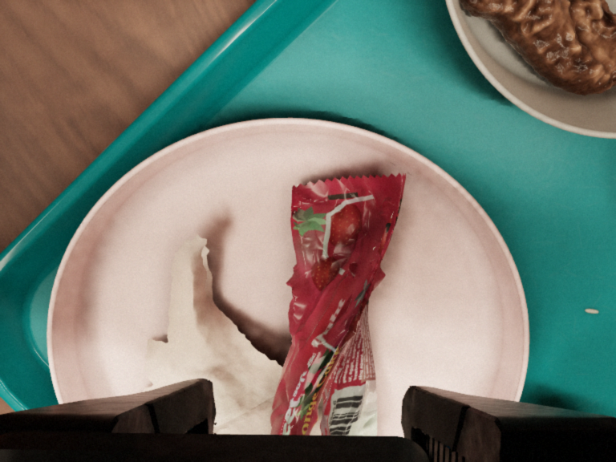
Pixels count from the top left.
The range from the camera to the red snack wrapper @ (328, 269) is twenty-four centimetres.
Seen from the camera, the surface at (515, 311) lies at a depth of twenty-four centimetres.
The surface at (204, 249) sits twenty-four centimetres from the camera.
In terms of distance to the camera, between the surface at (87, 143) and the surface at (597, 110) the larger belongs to the surface at (87, 143).
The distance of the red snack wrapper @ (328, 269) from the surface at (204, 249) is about five centimetres.
